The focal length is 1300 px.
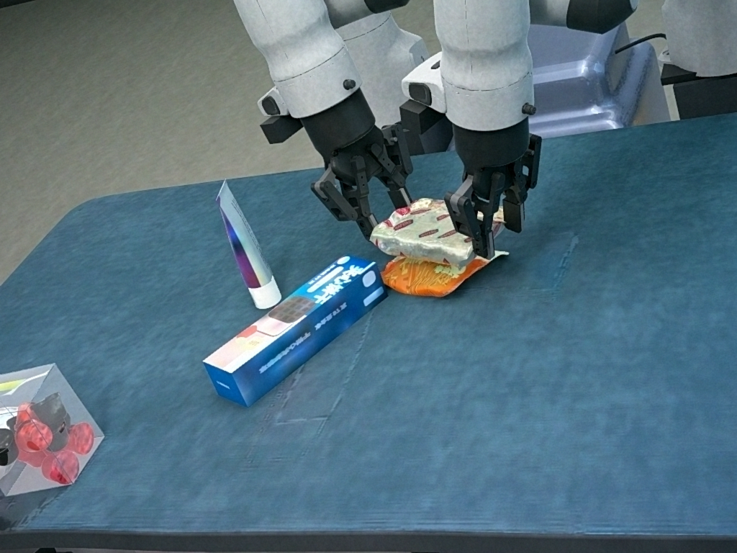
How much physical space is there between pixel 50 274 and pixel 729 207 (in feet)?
3.06

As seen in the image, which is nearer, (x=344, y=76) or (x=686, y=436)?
(x=686, y=436)

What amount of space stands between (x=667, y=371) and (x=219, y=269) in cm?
66.4

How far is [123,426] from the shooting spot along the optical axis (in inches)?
55.77

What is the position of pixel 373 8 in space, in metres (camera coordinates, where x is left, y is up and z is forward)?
(-0.005, 0.293, 1.415)

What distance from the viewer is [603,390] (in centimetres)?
120.3

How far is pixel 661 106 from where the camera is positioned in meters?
1.97

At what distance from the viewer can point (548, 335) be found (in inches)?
51.35

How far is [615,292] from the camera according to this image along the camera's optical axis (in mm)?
1330

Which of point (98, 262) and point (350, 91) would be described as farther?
point (98, 262)

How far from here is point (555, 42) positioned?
1849 millimetres

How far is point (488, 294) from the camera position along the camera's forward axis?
1.40m

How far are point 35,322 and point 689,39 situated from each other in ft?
3.03

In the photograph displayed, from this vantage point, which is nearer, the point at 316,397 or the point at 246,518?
the point at 246,518

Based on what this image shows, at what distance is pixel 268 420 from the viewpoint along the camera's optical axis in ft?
4.39

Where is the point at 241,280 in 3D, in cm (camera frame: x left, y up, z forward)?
(15.8, -0.5, 161.4)

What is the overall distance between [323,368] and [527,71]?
1.280 ft
